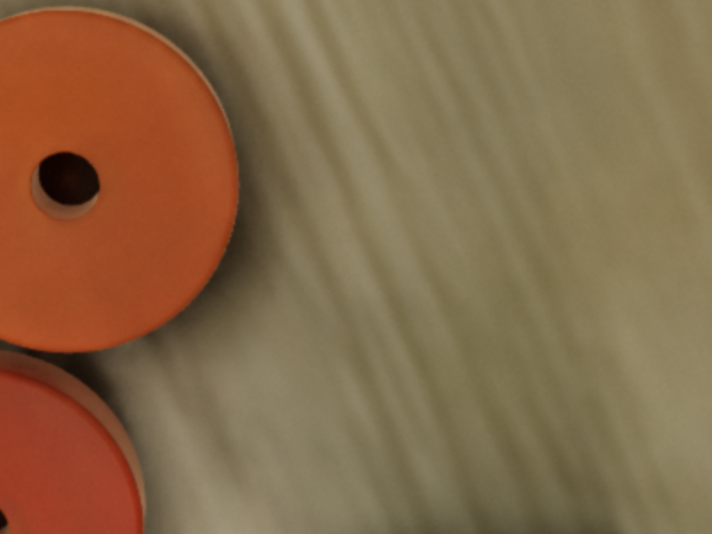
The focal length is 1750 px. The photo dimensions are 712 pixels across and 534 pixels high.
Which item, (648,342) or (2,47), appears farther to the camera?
(648,342)

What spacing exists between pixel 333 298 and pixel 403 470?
0.86 inches

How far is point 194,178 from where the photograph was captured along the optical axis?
0.594 feet

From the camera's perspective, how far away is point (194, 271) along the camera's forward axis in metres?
0.183

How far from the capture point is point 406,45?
192 millimetres

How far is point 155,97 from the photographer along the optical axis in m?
0.179

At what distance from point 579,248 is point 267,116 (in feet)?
0.124

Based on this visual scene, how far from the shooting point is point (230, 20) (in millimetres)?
189

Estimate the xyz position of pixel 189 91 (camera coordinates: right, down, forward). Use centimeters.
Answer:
(-1.7, -1.8, 17.9)

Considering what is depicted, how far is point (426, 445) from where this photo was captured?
0.200 m

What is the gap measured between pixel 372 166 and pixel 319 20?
17 millimetres

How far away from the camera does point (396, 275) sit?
19.6cm

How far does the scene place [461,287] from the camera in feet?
0.647

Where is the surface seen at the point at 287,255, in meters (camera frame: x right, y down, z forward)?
(-0.008, -0.001, 0.195)

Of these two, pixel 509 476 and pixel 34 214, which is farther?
pixel 509 476
